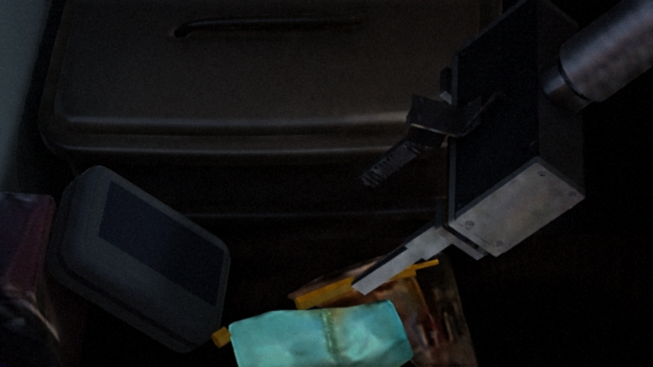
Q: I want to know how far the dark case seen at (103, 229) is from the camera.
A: 146 cm
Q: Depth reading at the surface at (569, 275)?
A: 151 cm
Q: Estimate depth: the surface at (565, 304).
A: 149 cm
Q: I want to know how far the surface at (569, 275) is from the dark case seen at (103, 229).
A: 34 cm
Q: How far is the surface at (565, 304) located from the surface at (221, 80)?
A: 34 cm
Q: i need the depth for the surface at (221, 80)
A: 163 cm
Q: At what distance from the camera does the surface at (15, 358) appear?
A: 147 cm
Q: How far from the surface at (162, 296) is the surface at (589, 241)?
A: 32 cm
